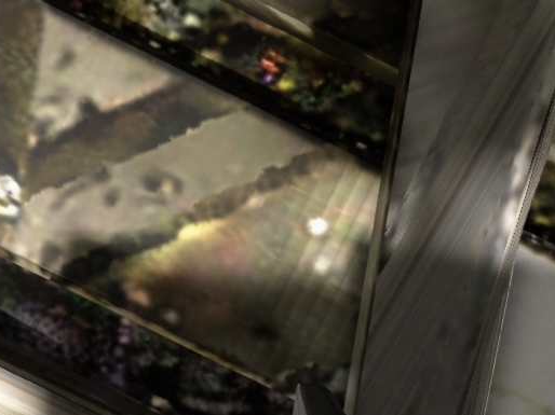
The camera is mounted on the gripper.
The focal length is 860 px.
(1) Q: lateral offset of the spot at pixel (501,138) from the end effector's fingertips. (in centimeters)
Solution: 6.5cm to the right.
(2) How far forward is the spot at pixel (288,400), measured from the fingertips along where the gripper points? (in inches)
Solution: Around 1.7in forward.
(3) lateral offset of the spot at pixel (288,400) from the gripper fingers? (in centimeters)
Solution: 3.2cm to the right, roughly.
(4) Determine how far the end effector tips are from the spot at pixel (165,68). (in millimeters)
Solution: It's 73mm.
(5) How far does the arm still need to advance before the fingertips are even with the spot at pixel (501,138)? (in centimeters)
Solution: Around 5.9cm to go.
